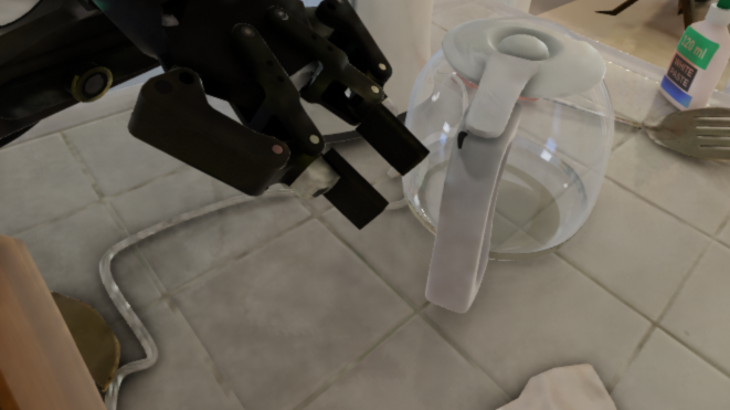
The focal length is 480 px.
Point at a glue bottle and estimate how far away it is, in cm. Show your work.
Pixel: (678, 87)
Opposite edges: (684, 31), (729, 54)
Size in the image = √((729 - 684)² + (54 - 31)²) = 51 px
Actual size ≈ 5.2 cm
Distance = focal length × actual size / size in the image = 480 × 5.2 / 51 = 48.9 cm
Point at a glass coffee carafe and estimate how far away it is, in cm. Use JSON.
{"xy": [519, 77], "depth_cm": 27.1}
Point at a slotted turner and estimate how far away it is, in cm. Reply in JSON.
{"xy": [686, 126], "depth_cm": 48.9}
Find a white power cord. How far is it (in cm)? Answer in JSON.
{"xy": [112, 396], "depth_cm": 24.7}
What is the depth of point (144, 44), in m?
0.211
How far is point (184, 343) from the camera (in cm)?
27.8
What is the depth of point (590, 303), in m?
0.325
